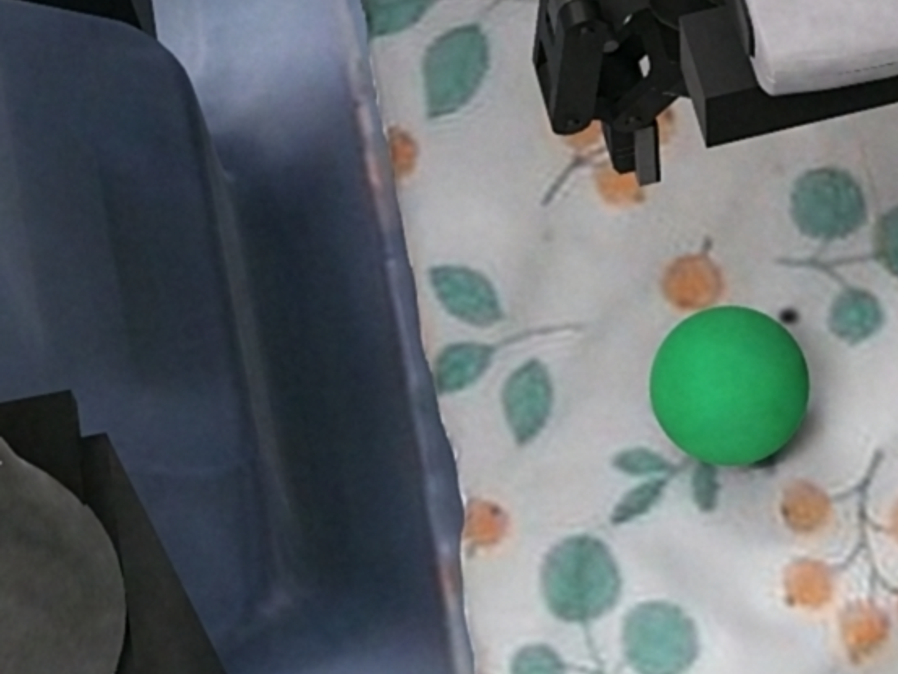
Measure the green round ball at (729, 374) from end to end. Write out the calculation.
Actual size ≈ 6.0 cm
Opposite edges: (729, 305), (729, 466)
Size in pixels = 466 − 305 = 161 px
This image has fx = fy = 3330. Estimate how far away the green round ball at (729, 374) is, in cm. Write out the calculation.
Depth = focal length × actual size ÷ size in pixels = 3330 × 6.0 ÷ 161 = 124.1 cm
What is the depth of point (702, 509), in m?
1.264
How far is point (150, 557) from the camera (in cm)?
135.7
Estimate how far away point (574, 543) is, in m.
1.261
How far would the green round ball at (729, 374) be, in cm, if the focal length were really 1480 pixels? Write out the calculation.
Depth = focal length × actual size ÷ size in pixels = 1480 × 6.0 ÷ 161 = 55.2 cm
